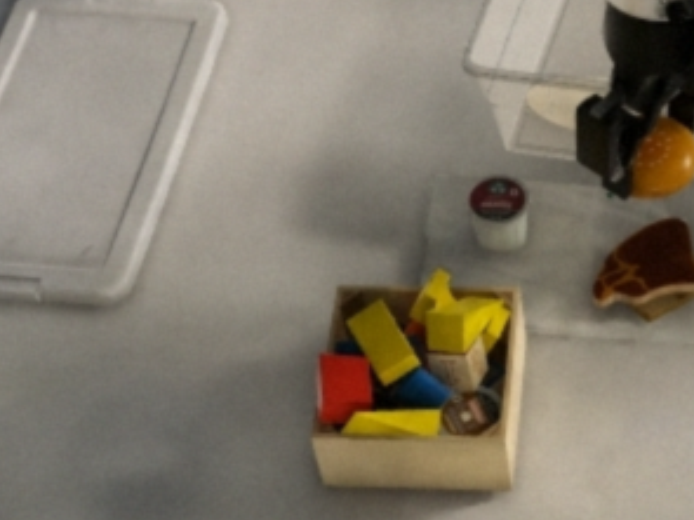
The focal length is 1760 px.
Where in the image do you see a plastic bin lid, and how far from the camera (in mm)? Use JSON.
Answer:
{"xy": [62, 128], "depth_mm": 1491}

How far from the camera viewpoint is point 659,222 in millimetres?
1314

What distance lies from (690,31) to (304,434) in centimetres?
40.4

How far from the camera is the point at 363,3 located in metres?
1.552

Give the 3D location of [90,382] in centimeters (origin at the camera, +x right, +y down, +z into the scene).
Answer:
(-19.2, 9.2, 132.4)

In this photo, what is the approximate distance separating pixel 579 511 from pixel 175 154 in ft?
1.547

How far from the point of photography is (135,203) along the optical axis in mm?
1417

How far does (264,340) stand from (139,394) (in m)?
0.101

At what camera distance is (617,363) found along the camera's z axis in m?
1.267

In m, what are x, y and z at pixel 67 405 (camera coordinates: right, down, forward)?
(-0.208, 0.108, 1.313)

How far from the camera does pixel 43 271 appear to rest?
1.384 meters

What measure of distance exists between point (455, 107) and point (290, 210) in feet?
0.547

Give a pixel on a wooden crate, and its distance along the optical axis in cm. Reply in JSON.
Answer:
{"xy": [372, 462], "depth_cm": 120.3}

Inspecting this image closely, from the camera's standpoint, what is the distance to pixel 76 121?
149.4 centimetres

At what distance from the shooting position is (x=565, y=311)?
1.299 meters

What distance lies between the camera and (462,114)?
1.448 metres

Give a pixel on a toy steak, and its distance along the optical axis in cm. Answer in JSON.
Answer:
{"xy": [641, 257], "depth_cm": 129.6}

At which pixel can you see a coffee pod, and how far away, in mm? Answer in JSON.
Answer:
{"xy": [506, 215], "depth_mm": 1308}
